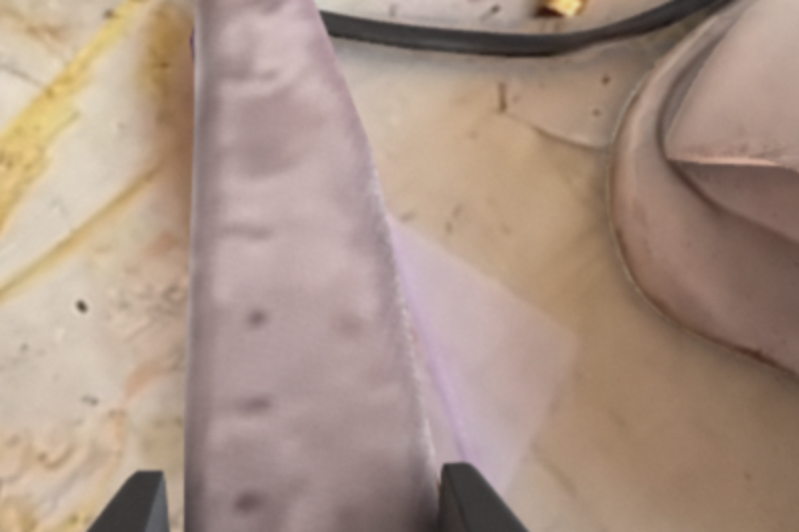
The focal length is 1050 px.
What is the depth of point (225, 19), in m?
0.13
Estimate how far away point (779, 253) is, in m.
0.20
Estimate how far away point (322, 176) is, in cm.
12.0
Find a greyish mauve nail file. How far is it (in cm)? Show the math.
Location: (310, 270)
Opposite edges: (188, 271), (398, 271)
Size in the image = 398 - 188 = 210 px
Physical size: about 2.3 cm
Distance from the camera = focal length * physical size / size in the image = 1050 * 2.3 / 210 = 11.5 cm
